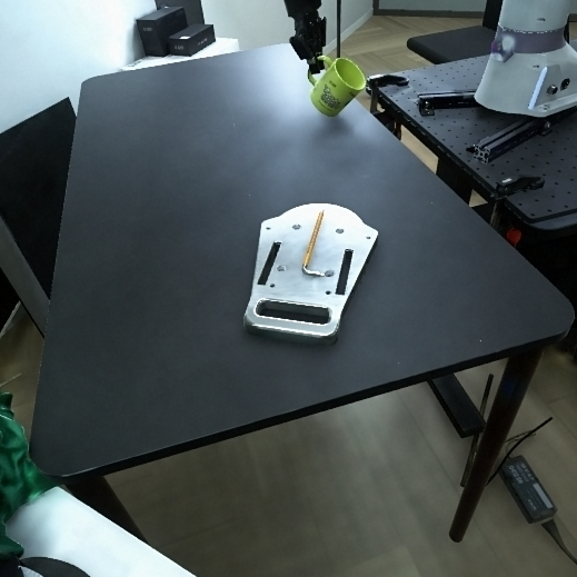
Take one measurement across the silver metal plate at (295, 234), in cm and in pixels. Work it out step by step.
True span ≈ 15.4 cm
Edge pixels: (255, 262), (358, 282)
Apparent span = √((358 - 255)² + (282 - 262)²) = 105 px
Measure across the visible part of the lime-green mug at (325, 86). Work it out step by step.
True span ≈ 11.9 cm
Edge pixels: (311, 101), (351, 61)
Apparent span = √((351 - 311)² + (101 - 61)²) = 57 px
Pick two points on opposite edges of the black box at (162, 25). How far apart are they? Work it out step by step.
True span ≈ 18.5 cm
Edge pixels: (158, 10), (170, 53)
Apparent span = √((170 - 158)² + (53 - 10)²) = 45 px
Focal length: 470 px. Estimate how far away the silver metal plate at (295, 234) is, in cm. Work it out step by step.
Depth = focal length · true span / apparent span = 470 · 15.4 / 105 = 68.9 cm
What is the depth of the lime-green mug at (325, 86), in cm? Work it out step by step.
Depth = focal length · true span / apparent span = 470 · 11.9 / 57 = 98.1 cm
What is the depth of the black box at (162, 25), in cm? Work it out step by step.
Depth = focal length · true span / apparent span = 470 · 18.5 / 45 = 193.2 cm
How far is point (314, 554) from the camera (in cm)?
108.7
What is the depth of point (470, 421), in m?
1.262
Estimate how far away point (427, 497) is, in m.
1.159
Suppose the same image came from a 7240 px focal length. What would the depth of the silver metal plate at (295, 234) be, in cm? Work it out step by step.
Depth = focal length · true span / apparent span = 7240 · 15.4 / 105 = 1061.9 cm
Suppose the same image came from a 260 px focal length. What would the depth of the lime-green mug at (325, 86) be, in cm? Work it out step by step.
Depth = focal length · true span / apparent span = 260 · 11.9 / 57 = 54.3 cm
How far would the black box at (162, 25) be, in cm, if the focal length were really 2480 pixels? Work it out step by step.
Depth = focal length · true span / apparent span = 2480 · 18.5 / 45 = 1019.6 cm
